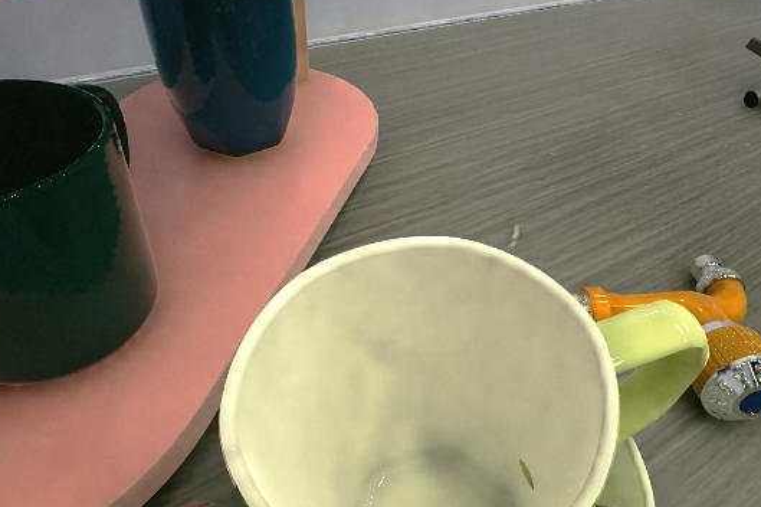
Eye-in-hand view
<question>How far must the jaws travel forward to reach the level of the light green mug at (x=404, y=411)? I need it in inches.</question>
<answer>2.4</answer>
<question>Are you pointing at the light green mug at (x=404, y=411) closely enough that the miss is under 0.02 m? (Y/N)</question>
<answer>N</answer>
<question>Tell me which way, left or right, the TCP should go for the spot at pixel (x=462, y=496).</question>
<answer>right</answer>
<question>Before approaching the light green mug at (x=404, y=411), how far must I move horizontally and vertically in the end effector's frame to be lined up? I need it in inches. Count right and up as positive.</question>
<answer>[-0.1, -1.4]</answer>
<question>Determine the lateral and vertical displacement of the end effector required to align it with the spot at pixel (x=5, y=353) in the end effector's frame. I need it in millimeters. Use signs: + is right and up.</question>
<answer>[-142, -14]</answer>
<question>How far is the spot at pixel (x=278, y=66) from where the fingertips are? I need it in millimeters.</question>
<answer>256</answer>
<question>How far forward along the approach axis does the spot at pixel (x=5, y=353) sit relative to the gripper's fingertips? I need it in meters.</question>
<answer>0.067</answer>
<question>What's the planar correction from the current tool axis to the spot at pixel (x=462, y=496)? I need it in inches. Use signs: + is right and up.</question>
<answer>[0.8, -2.6]</answer>
